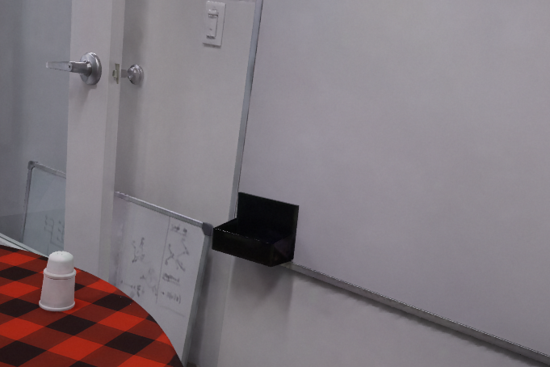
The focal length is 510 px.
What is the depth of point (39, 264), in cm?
77.6
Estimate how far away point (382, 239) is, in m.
1.328
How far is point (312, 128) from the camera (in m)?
1.367
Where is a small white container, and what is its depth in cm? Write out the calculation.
Location: (53, 295)
Edges: (56, 311), (58, 251)
Apparent span = √((58 − 56)² + (311 − 251)²) = 60 px
Actual span ≈ 7.7 cm
Distance = focal length × actual span ÷ apparent span = 510 × 7.7 ÷ 60 = 65.5 cm
